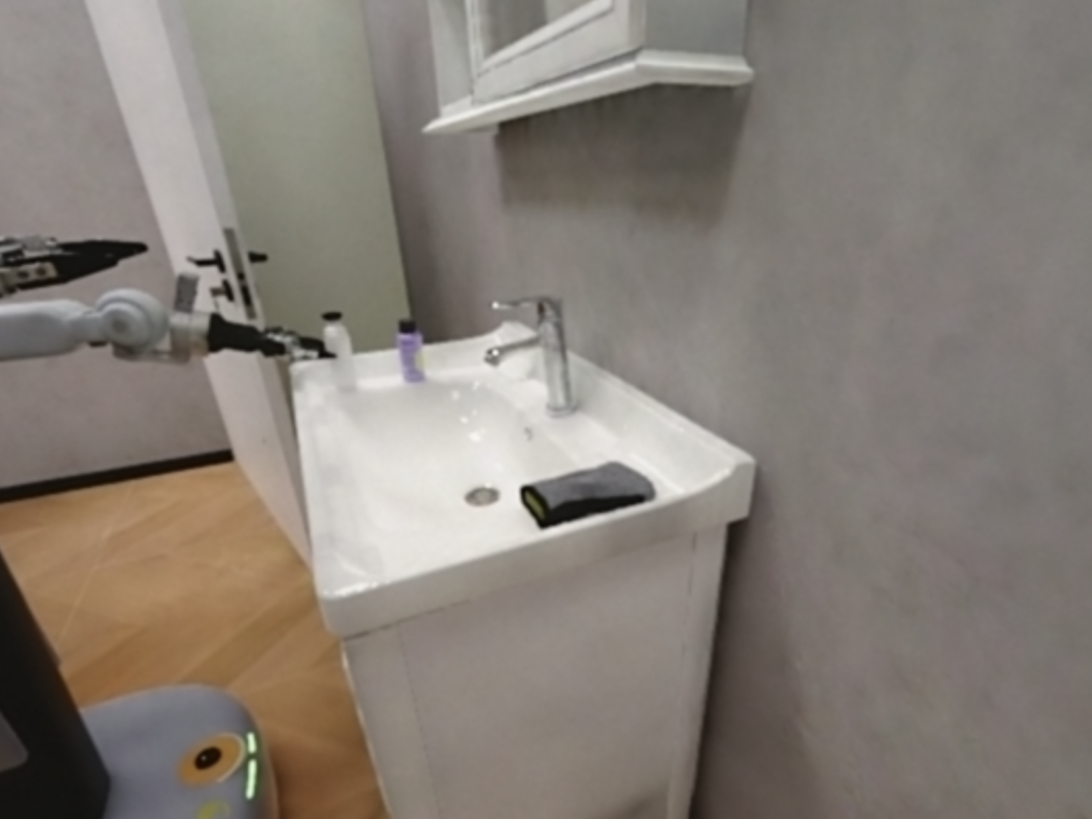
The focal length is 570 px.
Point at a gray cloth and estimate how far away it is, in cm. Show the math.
Pixel: (600, 480)
Edge pixels: (527, 508), (646, 477)
Apparent size = √((646 − 527)² + (508 − 477)²) = 123 px
Actual size ≈ 15.1 cm
Depth = focal length × actual size / apparent size = 570 × 15.1 / 123 = 70.0 cm
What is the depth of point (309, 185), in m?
2.247
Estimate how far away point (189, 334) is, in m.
0.917
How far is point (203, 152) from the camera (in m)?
1.215
